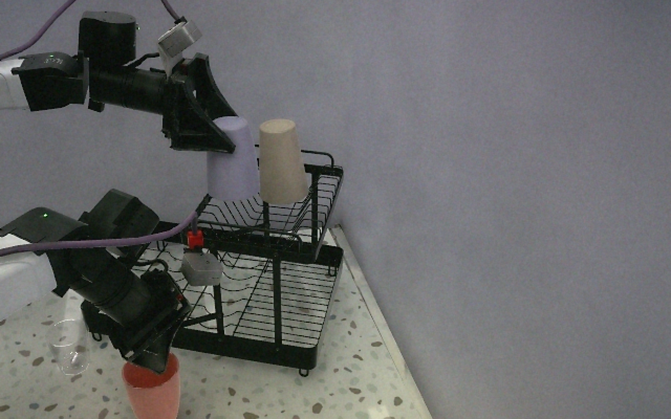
The black dish rack at (221, 239) to the clear cup at (70, 347), how far? Round it. Say it as you would aloud.

Thirty-eight centimetres.

Estimate the camera's range to the clear cup at (70, 347). Round it. Say it as you would aloud.

Ninety-six centimetres.

How far into the scene is the point at (517, 408), counting from the camera? Round it. Say it as you would aloud.

Seventy-two centimetres.

quick check: the black dish rack at (221, 239) or the beige cup at (279, 159) closer to cam?

The beige cup.

